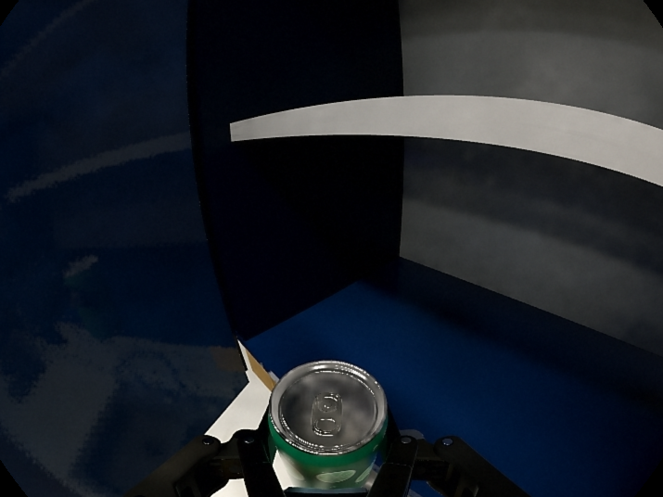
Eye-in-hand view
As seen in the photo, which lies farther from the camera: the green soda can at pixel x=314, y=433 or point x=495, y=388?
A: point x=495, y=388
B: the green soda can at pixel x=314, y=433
A
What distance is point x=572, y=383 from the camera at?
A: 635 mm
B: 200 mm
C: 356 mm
B
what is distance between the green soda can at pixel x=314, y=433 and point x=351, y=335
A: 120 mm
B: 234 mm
B
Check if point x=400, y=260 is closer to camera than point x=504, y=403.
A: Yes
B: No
B
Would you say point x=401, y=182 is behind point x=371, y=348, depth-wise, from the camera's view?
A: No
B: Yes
B
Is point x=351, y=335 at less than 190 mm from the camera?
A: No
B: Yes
A
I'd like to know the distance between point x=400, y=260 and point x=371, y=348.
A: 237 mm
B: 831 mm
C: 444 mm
A
